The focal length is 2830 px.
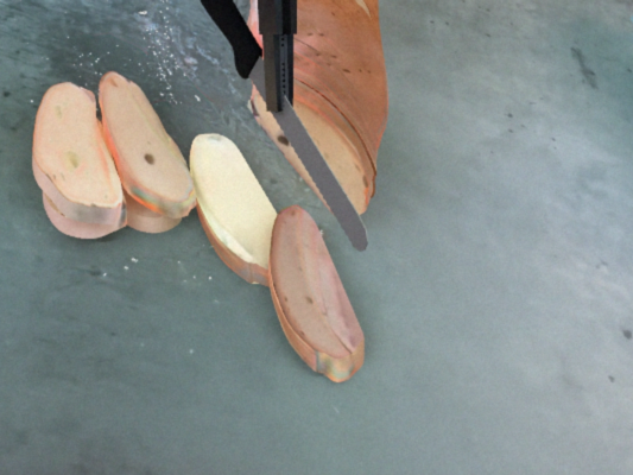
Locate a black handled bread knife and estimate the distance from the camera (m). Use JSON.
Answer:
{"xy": [287, 118], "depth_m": 2.043}

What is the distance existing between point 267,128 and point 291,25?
14.3cm

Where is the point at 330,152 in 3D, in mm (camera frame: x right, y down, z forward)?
(11, -63, 2118)

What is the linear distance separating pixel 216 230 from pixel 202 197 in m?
0.03

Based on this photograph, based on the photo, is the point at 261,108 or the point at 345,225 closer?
the point at 345,225

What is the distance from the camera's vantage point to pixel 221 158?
2113 millimetres

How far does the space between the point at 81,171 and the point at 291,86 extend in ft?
0.54

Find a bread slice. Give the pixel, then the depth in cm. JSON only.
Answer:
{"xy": [240, 230], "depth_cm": 206.9}

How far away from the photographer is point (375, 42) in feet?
7.22

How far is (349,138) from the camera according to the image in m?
2.10

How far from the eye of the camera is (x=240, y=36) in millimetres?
2071

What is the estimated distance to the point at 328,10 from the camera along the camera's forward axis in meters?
2.20

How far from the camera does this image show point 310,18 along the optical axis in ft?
7.20

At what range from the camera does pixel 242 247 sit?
2058 millimetres

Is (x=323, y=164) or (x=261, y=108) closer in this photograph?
(x=323, y=164)

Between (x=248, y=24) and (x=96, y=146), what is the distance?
231mm

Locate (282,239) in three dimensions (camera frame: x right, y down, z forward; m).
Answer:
(-0.025, 0.001, 2.064)

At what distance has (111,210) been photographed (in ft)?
6.59
